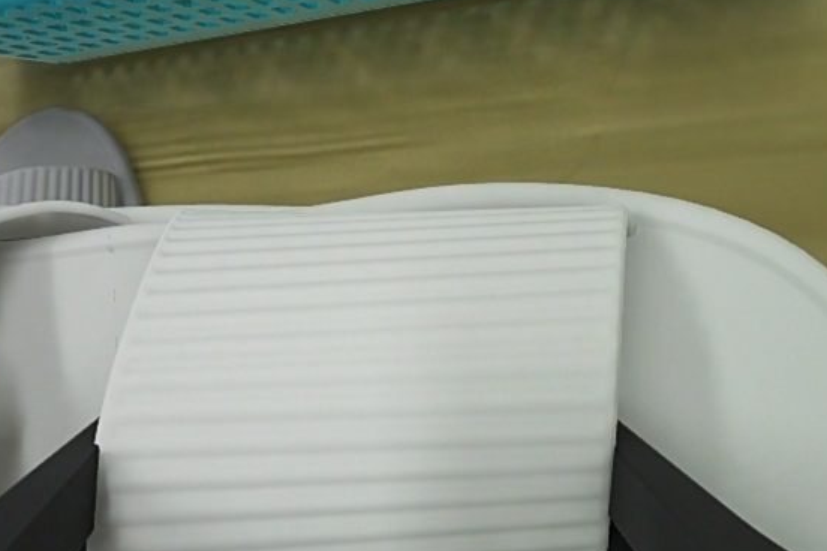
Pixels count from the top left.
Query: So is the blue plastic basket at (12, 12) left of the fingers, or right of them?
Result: Left
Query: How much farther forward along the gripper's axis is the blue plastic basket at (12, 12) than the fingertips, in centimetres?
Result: 15.4 centimetres
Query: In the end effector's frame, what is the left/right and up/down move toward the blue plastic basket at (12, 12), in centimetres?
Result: Left by 10.9 centimetres; up by 2.5 centimetres
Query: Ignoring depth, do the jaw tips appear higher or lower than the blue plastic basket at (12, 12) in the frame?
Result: Lower
